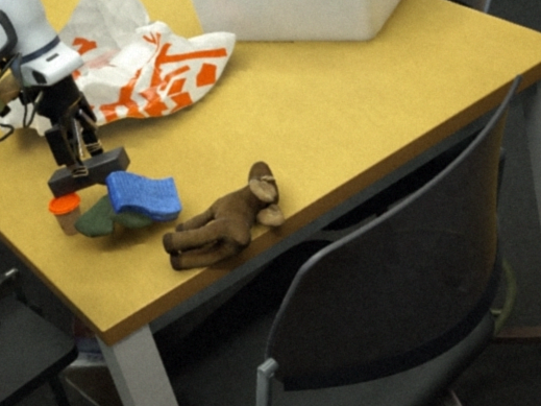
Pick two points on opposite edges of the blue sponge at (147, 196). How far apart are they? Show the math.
True span: about 11.5 cm
Endpoints: (107, 191), (180, 201)
Apparent span = sqrt((180 - 107)^2 + (201 - 191)^2) = 74 px
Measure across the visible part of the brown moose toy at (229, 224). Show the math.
True span: about 19.5 cm
Endpoints: (173, 269), (277, 186)
Apparent span = sqrt((277 - 173)^2 + (269 - 186)^2) = 133 px
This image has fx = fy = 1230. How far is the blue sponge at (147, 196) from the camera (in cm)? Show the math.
Depth = focal length * true span / apparent span = 1230 * 11.5 / 74 = 191.1 cm
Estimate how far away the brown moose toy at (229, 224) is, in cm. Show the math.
Depth = focal length * true span / apparent span = 1230 * 19.5 / 133 = 180.3 cm
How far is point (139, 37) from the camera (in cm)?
220.6
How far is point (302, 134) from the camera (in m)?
2.020
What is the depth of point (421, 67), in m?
2.106
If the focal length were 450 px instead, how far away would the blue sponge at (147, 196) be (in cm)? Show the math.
Depth = focal length * true span / apparent span = 450 * 11.5 / 74 = 69.9 cm
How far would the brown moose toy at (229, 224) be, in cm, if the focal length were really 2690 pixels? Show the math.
Depth = focal length * true span / apparent span = 2690 * 19.5 / 133 = 394.4 cm
